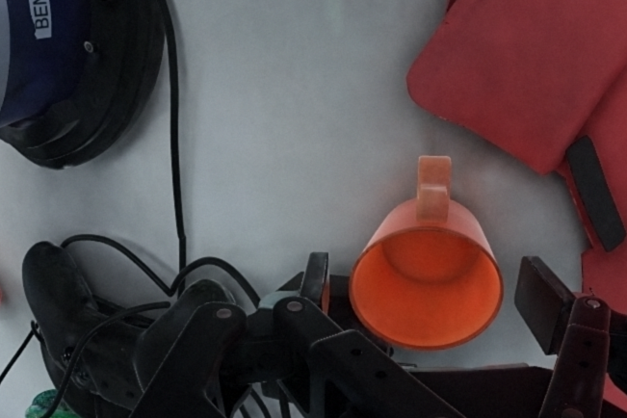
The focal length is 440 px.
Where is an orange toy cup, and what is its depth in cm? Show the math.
Pixel: (424, 297)
Edges: (392, 344), (471, 213)
Apparent size = sqrt((471 - 392)^2 + (344 - 213)^2) = 153 px
Actual size ≈ 6.2 cm
Depth = focal length * actual size / apparent size = 440 * 6.2 / 153 = 17.8 cm
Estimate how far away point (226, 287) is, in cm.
22.9
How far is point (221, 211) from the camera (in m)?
0.210
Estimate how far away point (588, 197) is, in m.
0.157
